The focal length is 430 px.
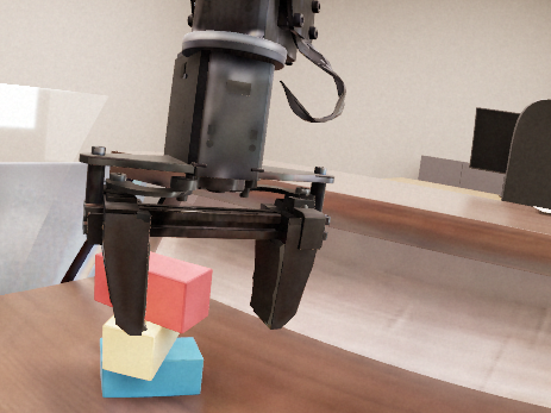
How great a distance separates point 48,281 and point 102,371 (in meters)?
0.42

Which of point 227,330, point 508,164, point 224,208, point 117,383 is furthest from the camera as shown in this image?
point 508,164

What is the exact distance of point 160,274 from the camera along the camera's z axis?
206 mm

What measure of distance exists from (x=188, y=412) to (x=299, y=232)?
0.440 feet

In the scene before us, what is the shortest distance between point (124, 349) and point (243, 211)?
101 millimetres

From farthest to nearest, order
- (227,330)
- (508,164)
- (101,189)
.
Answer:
(508,164) > (227,330) > (101,189)

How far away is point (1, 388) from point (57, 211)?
406 millimetres

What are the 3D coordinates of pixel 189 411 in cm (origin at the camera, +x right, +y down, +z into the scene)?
(-4.7, 11.8, 22.2)

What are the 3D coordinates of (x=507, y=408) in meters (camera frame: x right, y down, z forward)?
(0.165, 0.141, 0.248)

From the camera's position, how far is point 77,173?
1.888 feet

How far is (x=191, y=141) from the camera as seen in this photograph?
14.3cm

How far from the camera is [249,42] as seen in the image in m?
0.13

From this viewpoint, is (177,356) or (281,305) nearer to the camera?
(281,305)

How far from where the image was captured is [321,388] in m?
0.27

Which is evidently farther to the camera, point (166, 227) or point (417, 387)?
point (417, 387)

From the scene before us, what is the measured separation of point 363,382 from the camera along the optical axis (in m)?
0.28

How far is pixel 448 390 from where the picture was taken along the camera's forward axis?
272 millimetres

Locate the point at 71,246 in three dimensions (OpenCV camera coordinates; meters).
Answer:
(-0.305, 0.063, 0.589)

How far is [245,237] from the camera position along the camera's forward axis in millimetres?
163

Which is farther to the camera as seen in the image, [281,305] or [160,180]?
[160,180]

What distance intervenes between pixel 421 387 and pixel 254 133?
0.23m

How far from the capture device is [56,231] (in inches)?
22.08

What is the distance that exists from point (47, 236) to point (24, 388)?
395 mm
